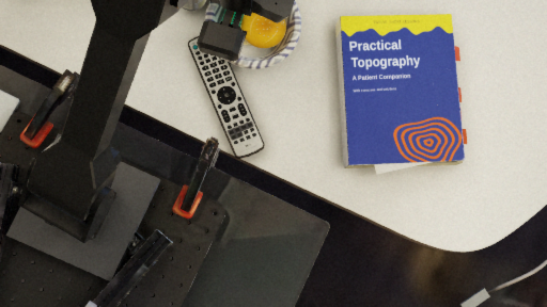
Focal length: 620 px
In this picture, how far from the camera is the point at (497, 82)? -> roughly 1037 mm
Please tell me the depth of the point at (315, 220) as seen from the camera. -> roughly 829 mm
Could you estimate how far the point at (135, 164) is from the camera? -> roughly 820 mm
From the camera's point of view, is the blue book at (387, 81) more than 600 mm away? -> yes
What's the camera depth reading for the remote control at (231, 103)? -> roughly 971 mm
